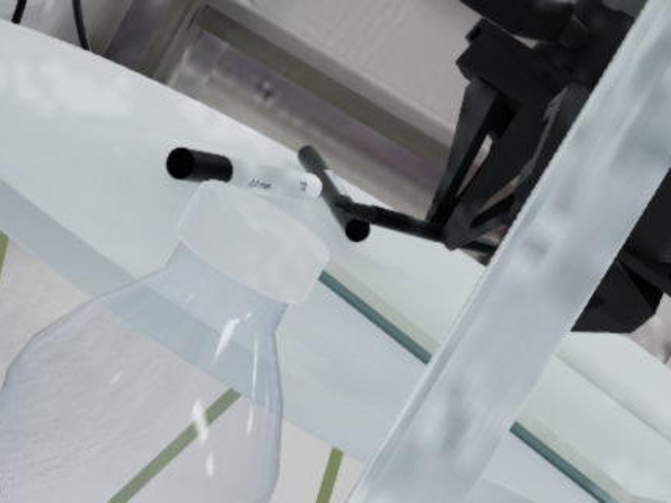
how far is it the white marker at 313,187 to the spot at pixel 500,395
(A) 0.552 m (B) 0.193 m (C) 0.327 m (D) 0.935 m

(A)

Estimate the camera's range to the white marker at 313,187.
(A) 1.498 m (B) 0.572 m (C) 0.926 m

(A)

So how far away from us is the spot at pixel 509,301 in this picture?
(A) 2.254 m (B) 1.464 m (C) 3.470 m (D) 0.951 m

(D)

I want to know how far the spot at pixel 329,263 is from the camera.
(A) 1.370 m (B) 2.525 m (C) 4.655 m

(A)

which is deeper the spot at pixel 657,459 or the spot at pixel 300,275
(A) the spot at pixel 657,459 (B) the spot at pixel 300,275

(A)

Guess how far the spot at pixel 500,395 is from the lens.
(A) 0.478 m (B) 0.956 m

(B)

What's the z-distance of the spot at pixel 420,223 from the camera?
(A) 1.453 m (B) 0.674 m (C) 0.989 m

(A)

